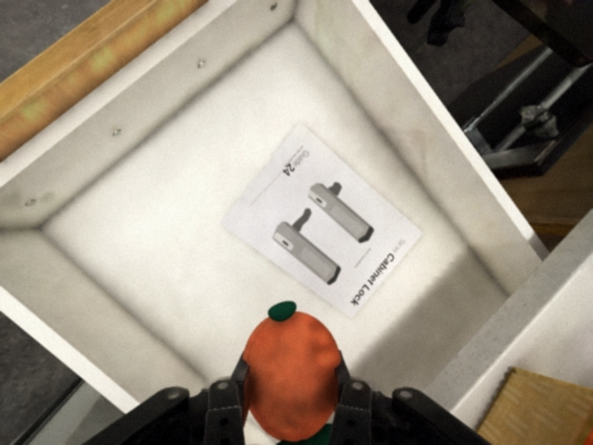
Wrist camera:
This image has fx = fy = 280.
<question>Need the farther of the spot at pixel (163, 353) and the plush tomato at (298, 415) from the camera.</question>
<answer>the spot at pixel (163, 353)</answer>
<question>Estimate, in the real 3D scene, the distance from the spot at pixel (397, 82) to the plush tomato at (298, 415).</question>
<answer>28.9 centimeters</answer>
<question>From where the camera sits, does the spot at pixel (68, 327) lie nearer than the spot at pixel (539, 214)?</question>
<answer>yes</answer>
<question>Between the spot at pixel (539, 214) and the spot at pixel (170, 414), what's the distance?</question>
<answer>41.1 centimeters</answer>
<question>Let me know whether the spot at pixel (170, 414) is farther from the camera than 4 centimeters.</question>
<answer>yes</answer>
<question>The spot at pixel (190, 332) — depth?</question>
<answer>32.4 centimeters</answer>
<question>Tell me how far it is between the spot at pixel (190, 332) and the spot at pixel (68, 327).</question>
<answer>12.3 centimeters</answer>
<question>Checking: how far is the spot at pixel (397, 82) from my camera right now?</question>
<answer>27.6 centimeters</answer>
